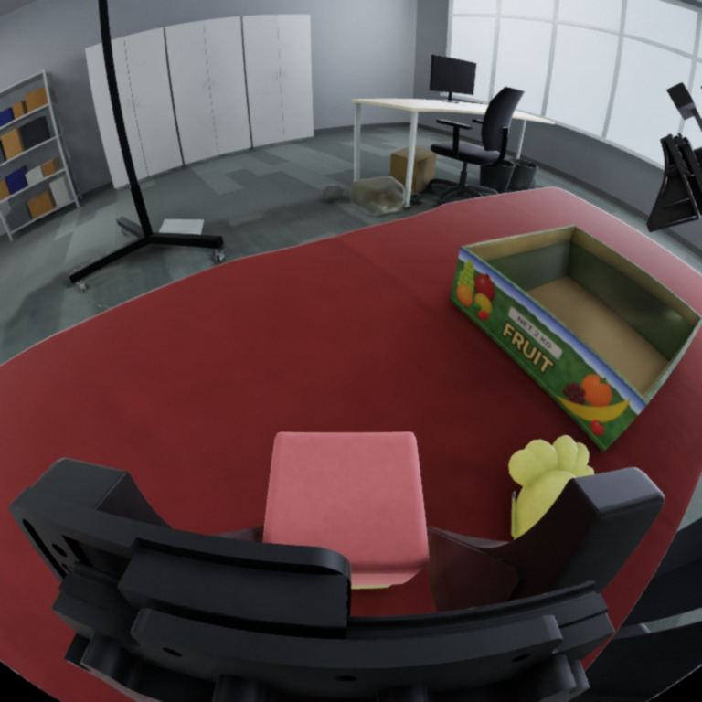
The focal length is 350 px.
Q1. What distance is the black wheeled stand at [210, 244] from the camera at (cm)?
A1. 183.0

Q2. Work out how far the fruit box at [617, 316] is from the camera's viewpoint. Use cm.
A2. 39.0

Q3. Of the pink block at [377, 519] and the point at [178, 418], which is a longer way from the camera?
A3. point at [178, 418]

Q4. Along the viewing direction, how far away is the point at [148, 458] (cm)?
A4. 25.8

